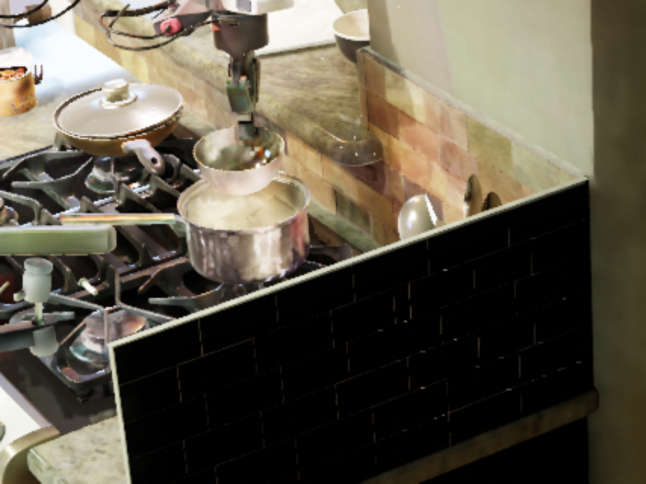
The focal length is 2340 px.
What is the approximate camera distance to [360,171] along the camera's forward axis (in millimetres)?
3287

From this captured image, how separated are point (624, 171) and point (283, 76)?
0.831 m

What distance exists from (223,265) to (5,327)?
487 mm

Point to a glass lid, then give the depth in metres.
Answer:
[129, 102], 3.535 metres

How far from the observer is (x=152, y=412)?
102.60 inches

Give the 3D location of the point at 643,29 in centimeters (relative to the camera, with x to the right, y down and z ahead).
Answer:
(36.0, -23.8, 263.3)

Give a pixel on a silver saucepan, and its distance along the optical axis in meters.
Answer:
[238,247], 3.099 meters

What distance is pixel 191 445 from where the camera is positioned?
8.702ft

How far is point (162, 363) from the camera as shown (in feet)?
8.493

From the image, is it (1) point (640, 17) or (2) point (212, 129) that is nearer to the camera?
(1) point (640, 17)

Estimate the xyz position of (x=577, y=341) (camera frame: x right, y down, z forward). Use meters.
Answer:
(0.315, 0.123, 2.905)

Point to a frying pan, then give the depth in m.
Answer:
(132,142), 3.472 m

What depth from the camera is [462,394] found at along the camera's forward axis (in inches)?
111.75

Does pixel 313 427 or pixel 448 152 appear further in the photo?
pixel 448 152

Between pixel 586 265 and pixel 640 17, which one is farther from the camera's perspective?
pixel 586 265

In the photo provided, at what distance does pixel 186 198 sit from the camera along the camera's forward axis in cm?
319.2

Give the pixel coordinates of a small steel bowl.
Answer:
[233, 162]

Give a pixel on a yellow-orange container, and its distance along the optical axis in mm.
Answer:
(12,67), 3874 mm

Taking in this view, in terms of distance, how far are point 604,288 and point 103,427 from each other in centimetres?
65.1

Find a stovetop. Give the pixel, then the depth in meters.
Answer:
(183, 297), 3.183 meters

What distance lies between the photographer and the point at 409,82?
3.120 meters

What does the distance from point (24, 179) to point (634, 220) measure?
1183mm

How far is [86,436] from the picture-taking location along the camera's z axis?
2.939 m
